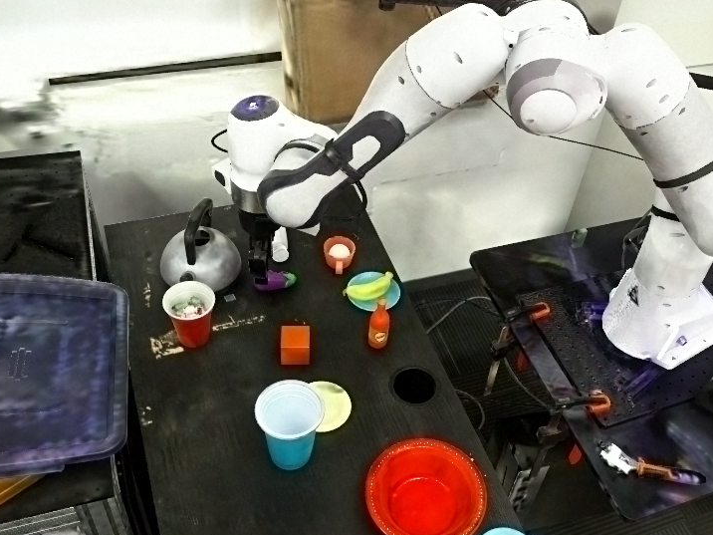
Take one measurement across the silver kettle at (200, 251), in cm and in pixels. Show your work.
Real span ≈ 13.1 cm
Opposite edges: (160, 272), (228, 238)
Span in the image = √((228 - 160)² + (272 - 238)²) = 76 px
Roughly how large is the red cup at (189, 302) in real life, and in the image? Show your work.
Real span ≈ 10.8 cm
Opposite edges: (179, 282), (208, 338)
Span in the image = √((208 - 179)² + (338 - 282)²) = 63 px
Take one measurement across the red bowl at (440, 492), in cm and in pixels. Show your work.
Real span ≈ 17.8 cm
Opposite edges: (365, 494), (486, 494)
Span in the image = 486 - 365 = 121 px
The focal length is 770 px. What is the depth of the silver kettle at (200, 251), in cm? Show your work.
Distance from the camera = focal length · real span / span in the image = 770 · 13.1 / 76 = 132.7 cm
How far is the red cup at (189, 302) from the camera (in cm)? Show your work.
Distance from the camera = focal length · real span / span in the image = 770 · 10.8 / 63 = 132.0 cm
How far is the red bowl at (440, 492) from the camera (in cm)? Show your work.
Distance from the camera = focal length · real span / span in the image = 770 · 17.8 / 121 = 113.3 cm
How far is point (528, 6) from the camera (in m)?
0.998
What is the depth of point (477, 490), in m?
1.143
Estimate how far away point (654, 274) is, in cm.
122.6
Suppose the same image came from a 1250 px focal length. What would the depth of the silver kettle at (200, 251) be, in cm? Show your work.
Distance from the camera = focal length · real span / span in the image = 1250 · 13.1 / 76 = 215.5 cm
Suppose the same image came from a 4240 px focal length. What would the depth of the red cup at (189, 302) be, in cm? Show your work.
Distance from the camera = focal length · real span / span in the image = 4240 · 10.8 / 63 = 726.9 cm
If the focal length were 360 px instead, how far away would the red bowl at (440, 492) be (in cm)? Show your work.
Distance from the camera = focal length · real span / span in the image = 360 · 17.8 / 121 = 53.0 cm
